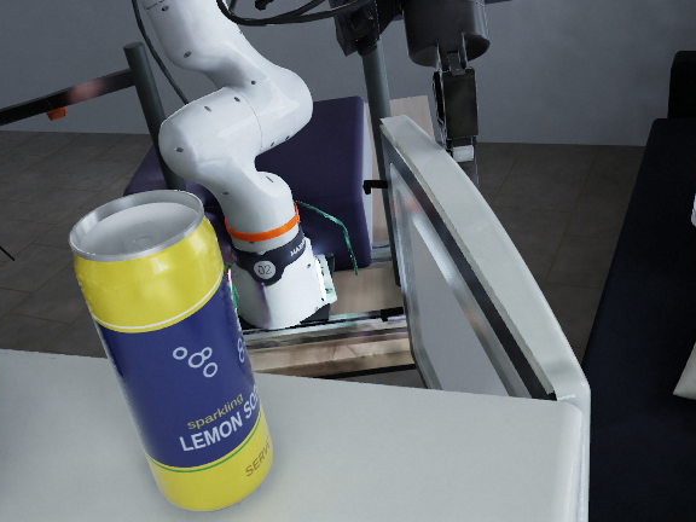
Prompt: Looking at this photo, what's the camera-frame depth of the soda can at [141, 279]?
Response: About 306 mm.

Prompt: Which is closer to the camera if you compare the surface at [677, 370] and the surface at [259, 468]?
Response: The surface at [259, 468].

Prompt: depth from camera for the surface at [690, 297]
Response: About 1736 mm.

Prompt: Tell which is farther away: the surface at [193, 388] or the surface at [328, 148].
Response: The surface at [328, 148].

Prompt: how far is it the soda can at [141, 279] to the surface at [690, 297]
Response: About 1655 mm.

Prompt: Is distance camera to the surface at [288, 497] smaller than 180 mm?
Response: No.

